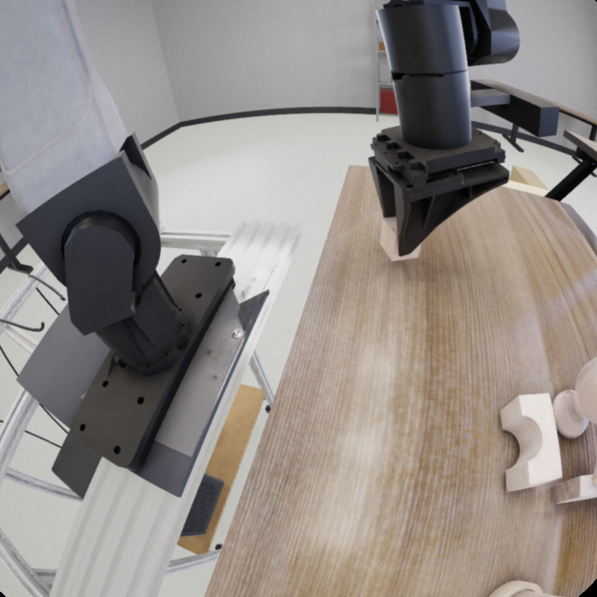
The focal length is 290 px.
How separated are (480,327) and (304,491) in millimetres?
194

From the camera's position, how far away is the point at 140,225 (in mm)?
117

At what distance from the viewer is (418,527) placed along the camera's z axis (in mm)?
128

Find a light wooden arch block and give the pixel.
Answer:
[541,433]

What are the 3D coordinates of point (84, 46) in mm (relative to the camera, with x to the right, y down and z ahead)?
(-97, -114, 68)

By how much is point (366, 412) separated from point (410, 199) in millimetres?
151

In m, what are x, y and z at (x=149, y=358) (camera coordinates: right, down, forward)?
(-0.103, 0.042, 0.179)

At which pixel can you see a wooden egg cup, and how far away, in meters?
[581, 404], 0.119 meters

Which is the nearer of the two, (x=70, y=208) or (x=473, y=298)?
(x=70, y=208)

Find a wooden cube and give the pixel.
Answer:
(388,244)

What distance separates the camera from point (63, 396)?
0.192 m

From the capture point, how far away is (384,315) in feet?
0.789

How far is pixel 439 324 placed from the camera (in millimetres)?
227

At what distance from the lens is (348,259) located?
29.1cm

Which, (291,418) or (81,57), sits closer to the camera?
(81,57)

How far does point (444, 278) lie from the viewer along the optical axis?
0.262 metres

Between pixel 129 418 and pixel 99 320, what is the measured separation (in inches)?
3.08

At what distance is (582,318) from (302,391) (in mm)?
305

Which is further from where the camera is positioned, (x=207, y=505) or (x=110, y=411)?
(x=207, y=505)

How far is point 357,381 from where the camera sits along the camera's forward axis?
0.667ft
